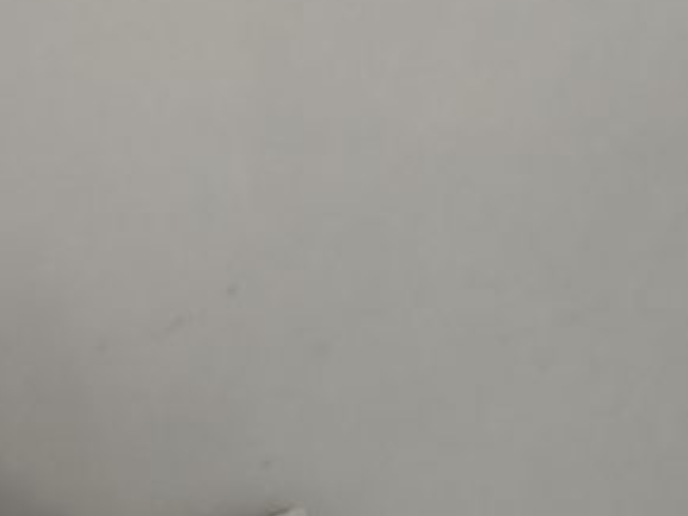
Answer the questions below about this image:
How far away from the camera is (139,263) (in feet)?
0.60

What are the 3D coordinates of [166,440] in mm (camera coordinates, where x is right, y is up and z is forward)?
(-26, -27, 190)

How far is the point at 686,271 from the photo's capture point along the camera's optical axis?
0.19 meters

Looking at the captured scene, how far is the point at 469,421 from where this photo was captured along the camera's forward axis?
0.632ft

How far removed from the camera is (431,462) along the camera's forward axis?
19.4cm

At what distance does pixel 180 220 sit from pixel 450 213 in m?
0.04

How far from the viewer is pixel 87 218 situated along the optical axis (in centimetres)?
18.1

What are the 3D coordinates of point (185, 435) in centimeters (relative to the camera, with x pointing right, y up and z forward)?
(-2.3, -2.6, 19.0)

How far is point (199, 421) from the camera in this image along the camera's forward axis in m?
0.19

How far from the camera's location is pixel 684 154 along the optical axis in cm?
18.5

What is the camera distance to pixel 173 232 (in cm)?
18.2

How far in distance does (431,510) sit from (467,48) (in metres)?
0.07

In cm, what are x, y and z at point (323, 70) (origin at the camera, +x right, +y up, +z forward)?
(-0.3, 2.6, 17.8)

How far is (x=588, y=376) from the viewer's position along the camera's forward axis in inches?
7.57
